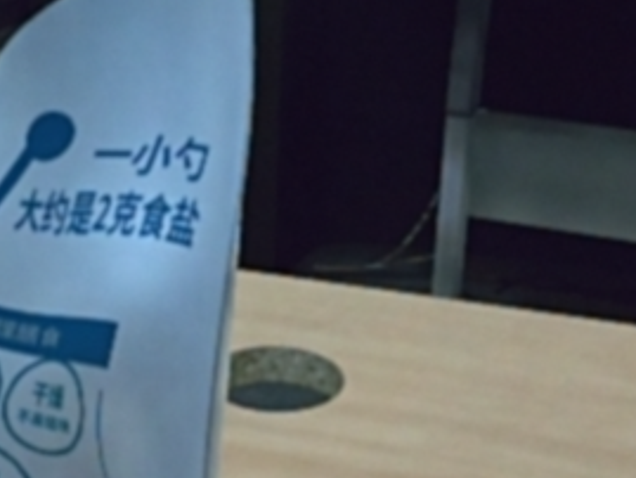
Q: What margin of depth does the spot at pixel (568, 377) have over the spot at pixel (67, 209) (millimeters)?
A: roughly 311 millimetres
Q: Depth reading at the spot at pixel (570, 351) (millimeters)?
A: roughly 466 millimetres
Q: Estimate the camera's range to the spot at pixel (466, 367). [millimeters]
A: roughly 449 millimetres
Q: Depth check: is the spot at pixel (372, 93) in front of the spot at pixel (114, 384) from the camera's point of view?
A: no
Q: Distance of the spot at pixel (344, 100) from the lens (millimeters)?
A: roughly 2044 millimetres
